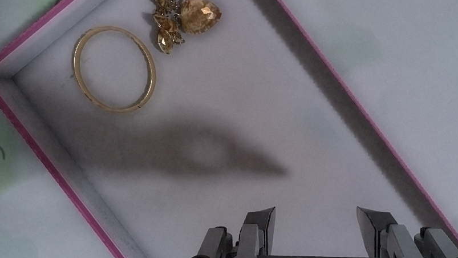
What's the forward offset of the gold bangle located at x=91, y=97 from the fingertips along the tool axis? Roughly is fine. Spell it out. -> two inches
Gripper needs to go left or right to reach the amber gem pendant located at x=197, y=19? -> left
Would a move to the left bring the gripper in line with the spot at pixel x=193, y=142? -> yes
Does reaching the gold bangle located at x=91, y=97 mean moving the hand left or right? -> left
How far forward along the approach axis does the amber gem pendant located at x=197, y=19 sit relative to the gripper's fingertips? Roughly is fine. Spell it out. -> two inches
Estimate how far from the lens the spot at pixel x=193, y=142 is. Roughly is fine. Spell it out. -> twelve inches
